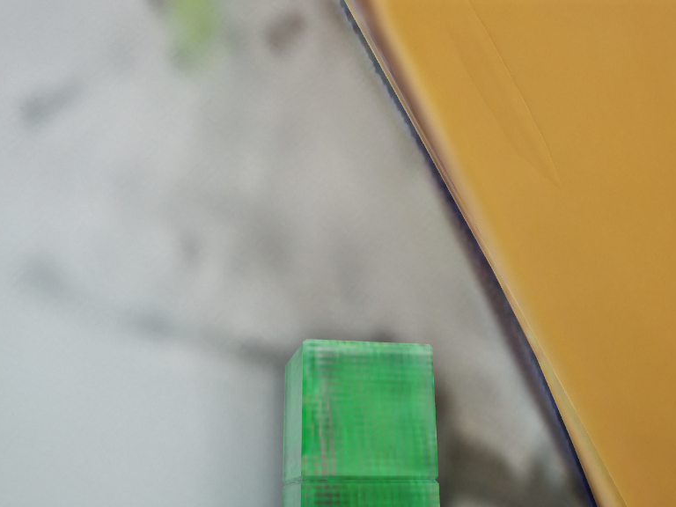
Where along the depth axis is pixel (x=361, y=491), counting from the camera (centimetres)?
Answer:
10.1cm.
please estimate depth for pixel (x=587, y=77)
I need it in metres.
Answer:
0.105m.
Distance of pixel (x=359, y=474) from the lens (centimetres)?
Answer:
10.1cm.
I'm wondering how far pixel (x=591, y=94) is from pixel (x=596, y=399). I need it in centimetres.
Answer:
4.9cm.
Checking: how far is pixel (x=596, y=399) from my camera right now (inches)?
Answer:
4.6in.
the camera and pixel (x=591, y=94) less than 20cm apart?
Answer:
Yes.
